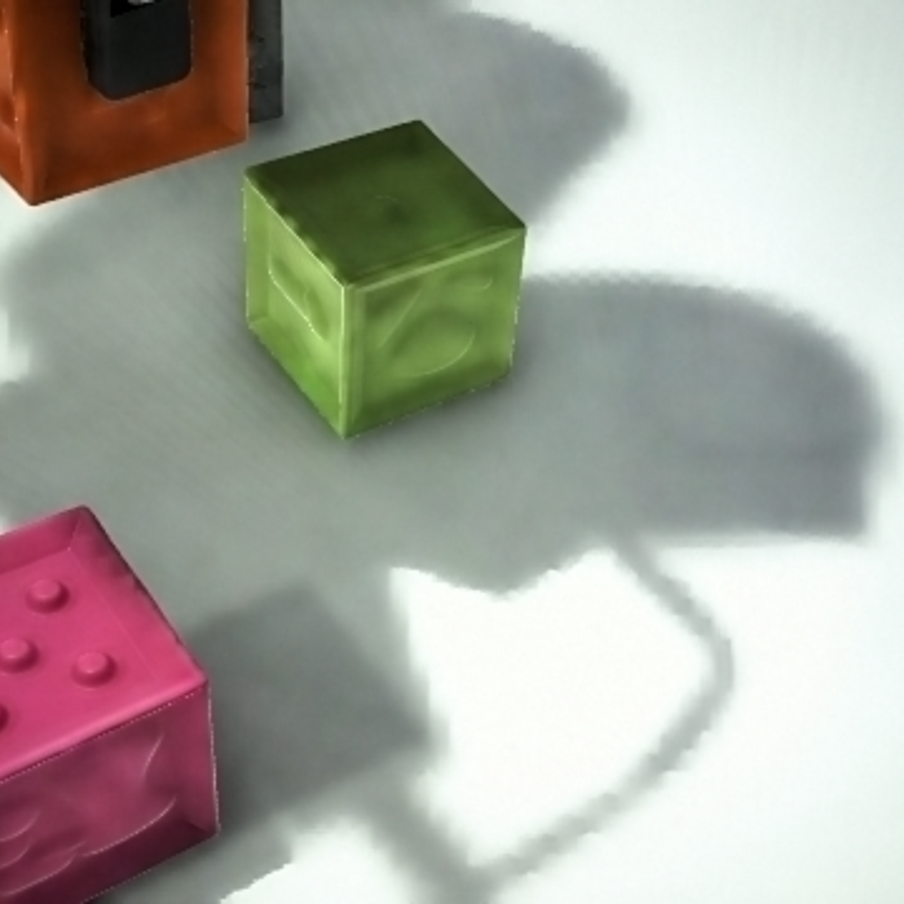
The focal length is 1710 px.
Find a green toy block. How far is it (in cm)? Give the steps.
Pixel: (433, 259)
Edge pixels: (348, 138), (425, 408)
Apparent size = sqrt((425 - 348)^2 + (408 - 138)^2) = 281 px
Physical size: about 7.4 cm
Distance = focal length * physical size / apparent size = 1710 * 7.4 / 281 = 45.0 cm
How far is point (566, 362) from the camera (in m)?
0.49
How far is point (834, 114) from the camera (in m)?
0.60
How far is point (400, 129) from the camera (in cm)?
46.2
